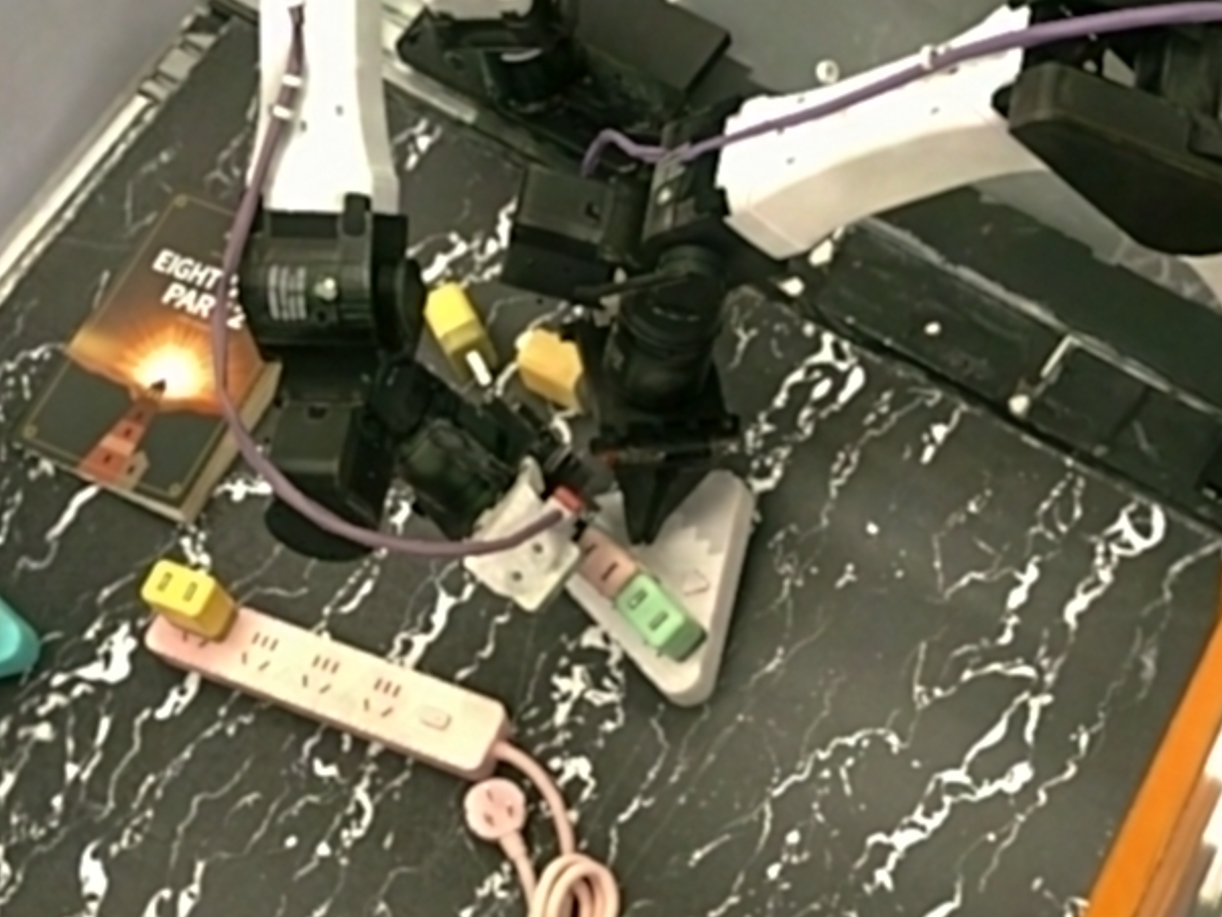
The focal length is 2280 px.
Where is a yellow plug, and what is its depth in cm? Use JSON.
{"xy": [175, 590], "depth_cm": 133.7}
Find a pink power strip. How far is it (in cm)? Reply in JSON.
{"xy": [324, 692], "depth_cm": 134.9}
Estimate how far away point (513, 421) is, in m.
1.226
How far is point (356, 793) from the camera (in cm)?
135.4
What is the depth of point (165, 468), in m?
1.431
